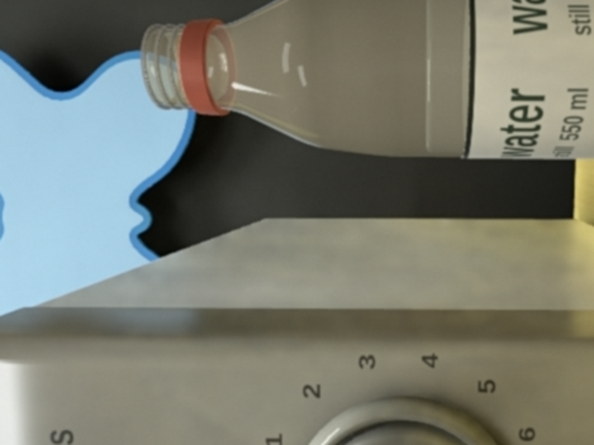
In this picture, how far from the camera is the surface at (280, 365) in millimeters? Number only.
141

Depth comparison between the clear bottle at (338, 37) and the surface at (535, 272): which is farther?
surface at (535, 272)

Could you check if the surface at (342, 191) is closer to the camera than 1000mm?
Yep.

